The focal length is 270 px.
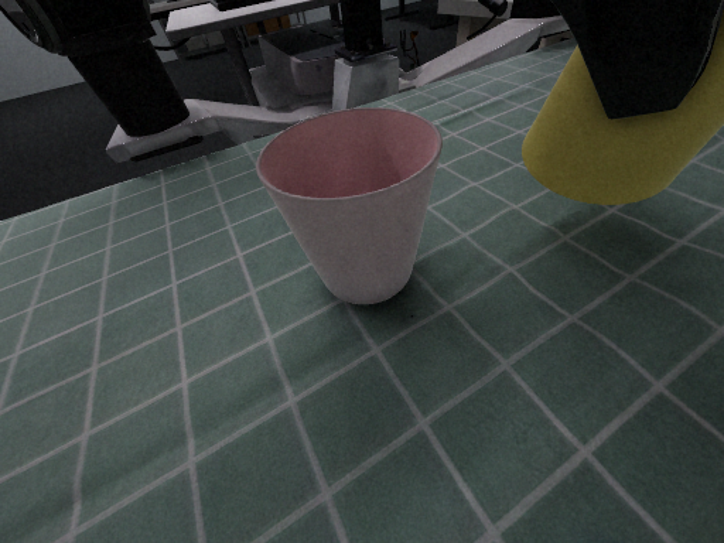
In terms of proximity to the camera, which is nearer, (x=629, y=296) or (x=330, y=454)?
(x=330, y=454)

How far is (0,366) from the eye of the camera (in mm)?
162

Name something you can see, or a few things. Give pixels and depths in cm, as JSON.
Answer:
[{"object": "pink cup", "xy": [337, 217], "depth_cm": 9.5}]

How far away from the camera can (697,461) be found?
10.0 cm

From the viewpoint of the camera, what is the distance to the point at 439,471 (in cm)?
10.7

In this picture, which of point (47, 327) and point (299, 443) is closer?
point (299, 443)

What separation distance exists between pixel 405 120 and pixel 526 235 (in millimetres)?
112

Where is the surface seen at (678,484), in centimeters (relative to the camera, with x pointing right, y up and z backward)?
(11.3, -7.6, -9.7)

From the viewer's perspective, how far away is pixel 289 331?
0.504ft

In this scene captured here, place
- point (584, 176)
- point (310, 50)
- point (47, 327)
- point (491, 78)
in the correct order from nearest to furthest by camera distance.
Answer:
point (584, 176)
point (47, 327)
point (491, 78)
point (310, 50)

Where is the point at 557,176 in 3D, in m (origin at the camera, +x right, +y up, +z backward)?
(0.103, 0.050, -0.143)

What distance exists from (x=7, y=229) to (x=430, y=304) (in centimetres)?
40.0

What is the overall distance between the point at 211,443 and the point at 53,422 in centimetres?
9.0

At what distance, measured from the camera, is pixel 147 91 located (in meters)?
0.267

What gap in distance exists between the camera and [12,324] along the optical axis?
183 mm

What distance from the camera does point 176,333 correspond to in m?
0.164

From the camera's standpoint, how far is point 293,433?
12.0 centimetres

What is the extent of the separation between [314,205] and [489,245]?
13.2 cm
